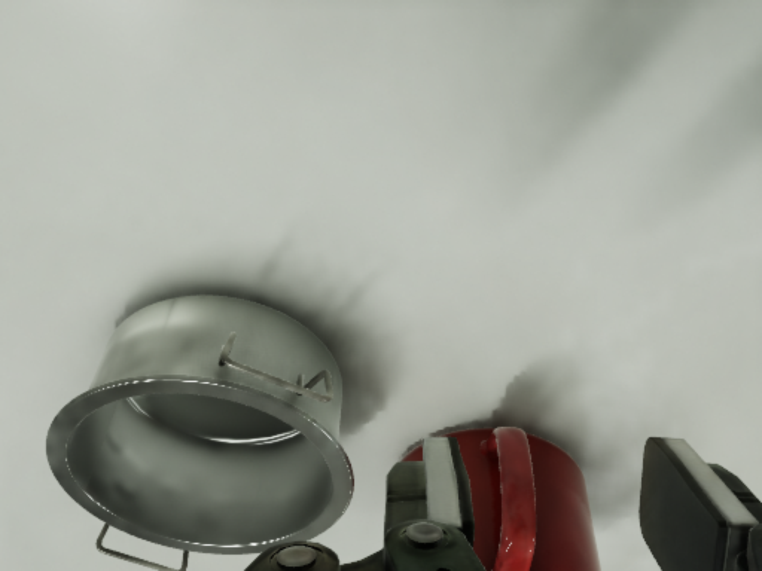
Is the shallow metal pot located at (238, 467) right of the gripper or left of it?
From what I can see, left.
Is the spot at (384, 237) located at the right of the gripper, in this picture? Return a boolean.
false
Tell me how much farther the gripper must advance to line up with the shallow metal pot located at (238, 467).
Estimated 14.3 centimeters.
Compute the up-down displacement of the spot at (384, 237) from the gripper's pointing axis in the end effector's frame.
3.3 centimeters up in the tool frame.
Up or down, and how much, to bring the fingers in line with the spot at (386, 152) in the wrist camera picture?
That's 6.0 centimeters up, gripper frame.
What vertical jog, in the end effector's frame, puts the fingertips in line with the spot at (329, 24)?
Looks like 9.3 centimeters up.
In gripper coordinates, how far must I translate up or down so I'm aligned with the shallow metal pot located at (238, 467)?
The gripper should go 6.5 centimeters down.
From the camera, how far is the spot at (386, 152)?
23.4 centimeters, roughly.
